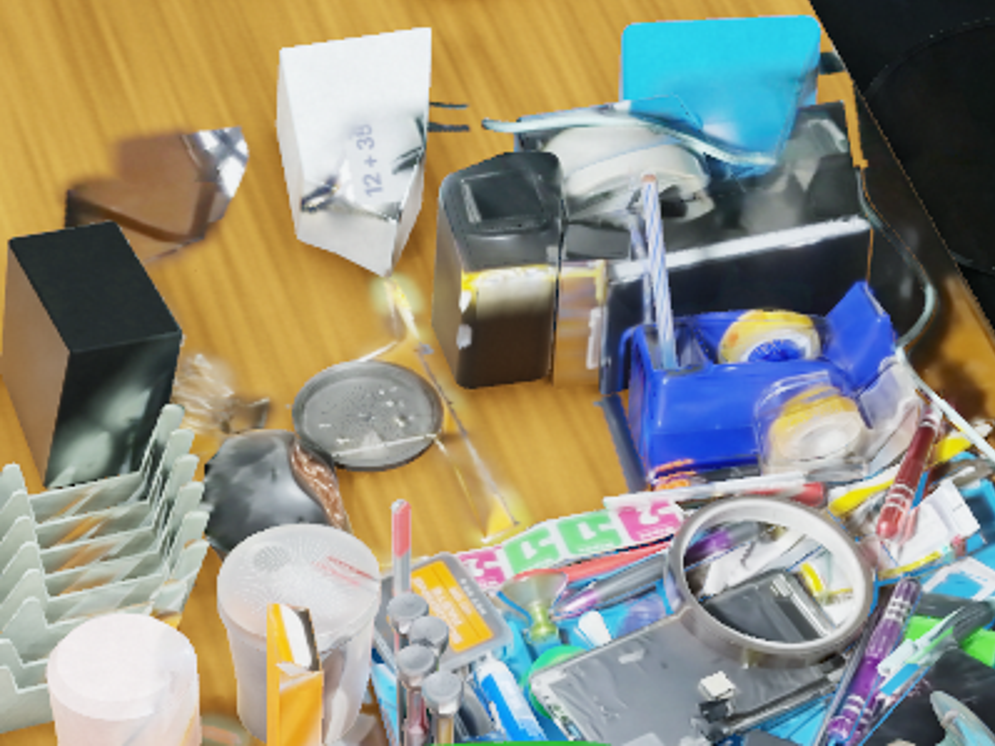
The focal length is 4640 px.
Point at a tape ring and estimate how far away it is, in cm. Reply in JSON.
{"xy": [729, 642], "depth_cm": 196.3}
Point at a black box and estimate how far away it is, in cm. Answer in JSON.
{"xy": [96, 353], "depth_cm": 197.6}
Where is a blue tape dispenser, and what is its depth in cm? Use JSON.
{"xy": [696, 410], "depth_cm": 205.0}
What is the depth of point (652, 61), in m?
2.17
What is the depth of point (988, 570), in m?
2.02
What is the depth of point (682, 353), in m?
2.06
